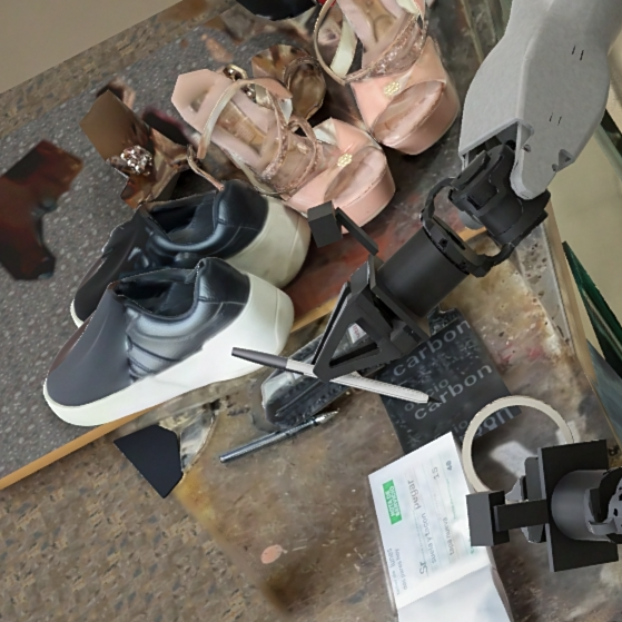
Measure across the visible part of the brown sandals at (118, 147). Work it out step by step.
Physical span ≈ 12.9 cm
Endpoints: (81, 120), (173, 188)
Apparent span = √((173 - 81)² + (188 - 120)²) = 114 px
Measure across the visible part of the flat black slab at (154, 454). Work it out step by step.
Physical span ≈ 5.2 cm
Endpoints: (138, 470), (176, 436)
Apparent span = √((176 - 138)² + (470 - 436)²) = 51 px
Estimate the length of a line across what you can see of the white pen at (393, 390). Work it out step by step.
Physical span ≈ 9.2 cm
Endpoints: (338, 377), (441, 402)
Apparent span = √((441 - 338)² + (402 - 377)²) = 106 px
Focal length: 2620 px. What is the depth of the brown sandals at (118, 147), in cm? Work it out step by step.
Depth = focal length × physical span / apparent span = 2620 × 12.9 / 114 = 296.5 cm
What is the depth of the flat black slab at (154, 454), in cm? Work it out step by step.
Depth = focal length × physical span / apparent span = 2620 × 5.2 / 51 = 267.1 cm
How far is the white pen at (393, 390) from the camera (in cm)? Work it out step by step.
Depth = focal length × physical span / apparent span = 2620 × 9.2 / 106 = 227.4 cm
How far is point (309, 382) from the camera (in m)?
2.538
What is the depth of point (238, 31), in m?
2.913
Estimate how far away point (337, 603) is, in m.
2.403
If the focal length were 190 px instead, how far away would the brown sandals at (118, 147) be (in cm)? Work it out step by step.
Depth = focal length × physical span / apparent span = 190 × 12.9 / 114 = 21.5 cm
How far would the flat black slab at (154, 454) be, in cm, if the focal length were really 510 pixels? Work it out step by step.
Depth = focal length × physical span / apparent span = 510 × 5.2 / 51 = 52.0 cm
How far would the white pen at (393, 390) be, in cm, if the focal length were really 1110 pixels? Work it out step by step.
Depth = focal length × physical span / apparent span = 1110 × 9.2 / 106 = 96.3 cm
